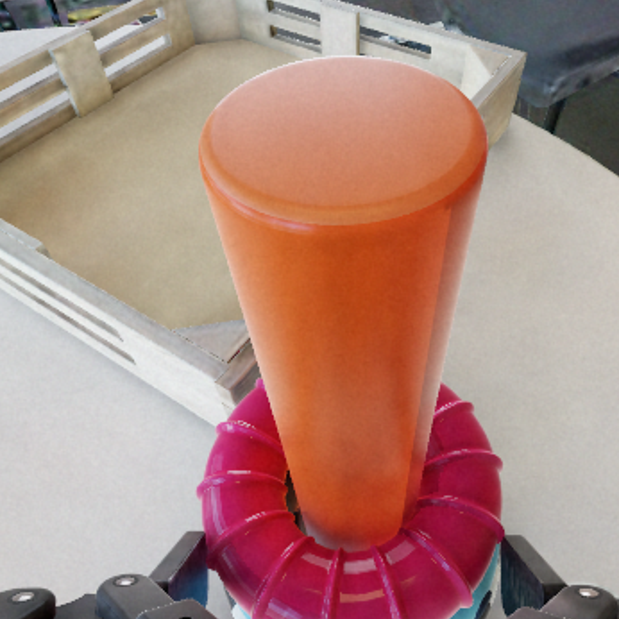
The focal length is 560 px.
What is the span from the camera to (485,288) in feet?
0.998

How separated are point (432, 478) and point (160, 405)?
15.3cm

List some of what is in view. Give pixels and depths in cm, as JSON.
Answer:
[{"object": "chair", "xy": [594, 22], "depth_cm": 116.6}, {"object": "ring holder", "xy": [310, 231], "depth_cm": 6.4}]

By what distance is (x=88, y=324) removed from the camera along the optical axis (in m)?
0.267

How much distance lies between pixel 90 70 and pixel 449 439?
0.380 metres

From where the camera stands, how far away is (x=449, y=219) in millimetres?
67

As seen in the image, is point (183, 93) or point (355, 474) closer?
point (355, 474)

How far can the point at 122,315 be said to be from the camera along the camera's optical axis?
0.781 feet

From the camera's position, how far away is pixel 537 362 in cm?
27.2

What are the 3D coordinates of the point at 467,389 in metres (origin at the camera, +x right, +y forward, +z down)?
(0.077, 0.265, 0.039)

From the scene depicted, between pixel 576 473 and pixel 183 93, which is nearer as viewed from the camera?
pixel 576 473

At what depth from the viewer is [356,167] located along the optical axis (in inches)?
2.66

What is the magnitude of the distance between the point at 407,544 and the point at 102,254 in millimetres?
252

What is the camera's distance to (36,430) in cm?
26.8

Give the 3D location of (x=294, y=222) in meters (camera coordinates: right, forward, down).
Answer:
(-0.002, 0.064, -0.010)

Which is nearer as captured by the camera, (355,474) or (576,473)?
(355,474)

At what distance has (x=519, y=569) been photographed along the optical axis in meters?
0.142

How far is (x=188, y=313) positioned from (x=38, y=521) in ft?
0.380
